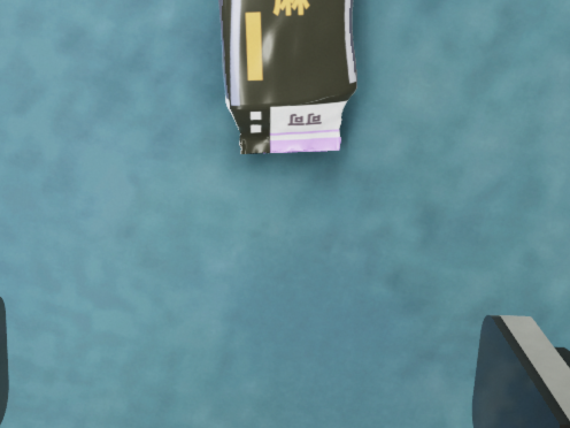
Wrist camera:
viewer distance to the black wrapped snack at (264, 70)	34.5 centimeters.
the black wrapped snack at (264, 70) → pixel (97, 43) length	8.1 centimeters.
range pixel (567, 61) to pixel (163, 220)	19.1 centimeters.
